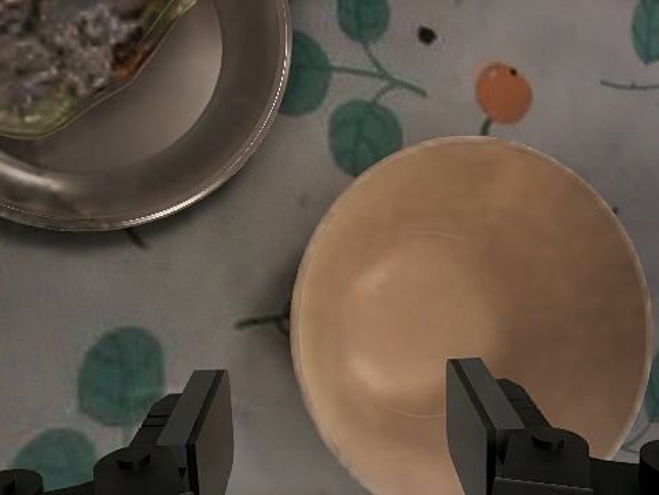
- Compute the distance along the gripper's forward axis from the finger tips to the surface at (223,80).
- around 13.4 centimetres
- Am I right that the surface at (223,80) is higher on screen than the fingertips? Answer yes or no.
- yes
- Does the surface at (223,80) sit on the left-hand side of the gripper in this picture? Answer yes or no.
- yes
